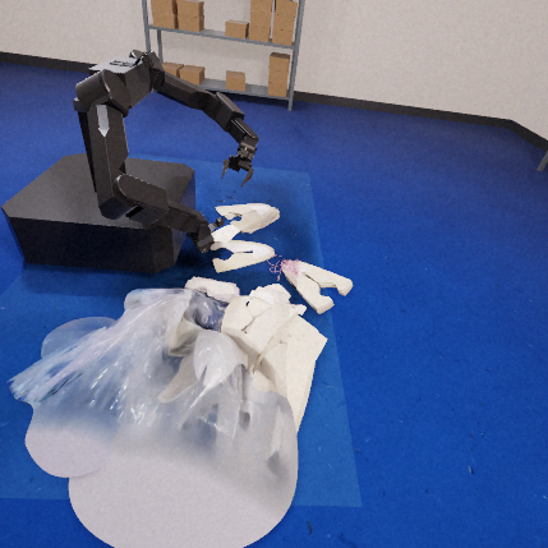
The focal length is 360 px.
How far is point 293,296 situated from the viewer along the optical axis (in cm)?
148.8

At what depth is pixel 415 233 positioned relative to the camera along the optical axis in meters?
1.995

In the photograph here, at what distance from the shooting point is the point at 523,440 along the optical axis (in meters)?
1.098

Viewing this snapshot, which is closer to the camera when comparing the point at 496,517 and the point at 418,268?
the point at 496,517

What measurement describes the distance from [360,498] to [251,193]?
1652 mm

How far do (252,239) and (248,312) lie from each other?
547 millimetres

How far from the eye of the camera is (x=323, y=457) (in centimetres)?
100.6

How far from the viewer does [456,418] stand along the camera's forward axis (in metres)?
1.134

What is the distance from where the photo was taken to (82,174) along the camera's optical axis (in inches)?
62.37

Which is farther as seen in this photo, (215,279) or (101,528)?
(215,279)

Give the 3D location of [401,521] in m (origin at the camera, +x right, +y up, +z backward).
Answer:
(0.317, -0.610, -0.905)

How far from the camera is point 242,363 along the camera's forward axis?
3.799 feet

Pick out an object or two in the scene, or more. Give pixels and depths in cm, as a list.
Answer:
- translucent plastic sheet (95, 372): 105.0 cm

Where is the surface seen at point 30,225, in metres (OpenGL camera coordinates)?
(-0.870, 0.177, -1.313)

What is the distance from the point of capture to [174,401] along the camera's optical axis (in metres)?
1.018

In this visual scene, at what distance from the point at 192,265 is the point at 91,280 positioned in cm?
39.2

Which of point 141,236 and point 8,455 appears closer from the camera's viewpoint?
point 8,455

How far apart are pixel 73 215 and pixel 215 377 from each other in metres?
0.808
